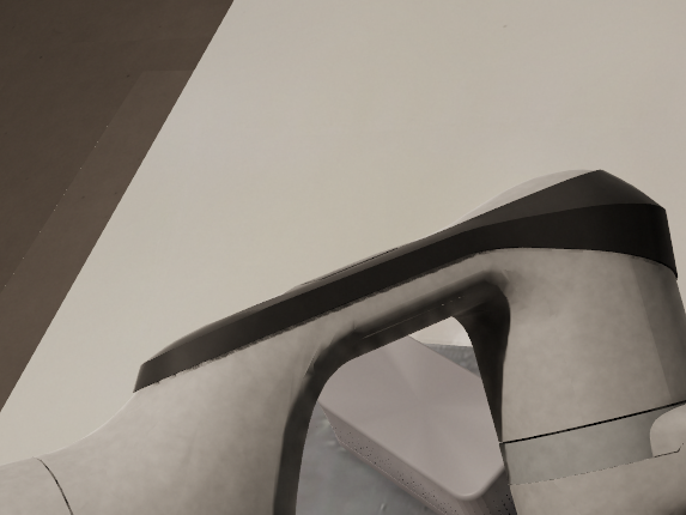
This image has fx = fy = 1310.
Verify: the spot at (468,77) has smaller depth from the camera than the spot at (479,444). Yes or no?
No.
Checking: how far is the spot at (254,135) from my camera right now? Tell me briefly.
About 126.2 cm from the camera.
closer one? the spot at (177,223) / the spot at (380,314)
Answer in a sentence.
The spot at (380,314) is nearer.
How far is the spot at (420,153) beyond the spot at (631,365) as seen from the camera? Answer in a sentence.
The gap is 59.6 cm.
Measure the spot at (468,77) to the spot at (479,444), straight line. Tell me briefly.
About 44.3 cm.
Roughly how far is the spot at (254,135) from the spot at (177,223) in the actual scene? Tell me briefly.
About 11.8 cm.
Tell me the distance between the spot at (420,153) and the spot at (631,365). Answer in a sentence.
They're about 61.4 cm apart.
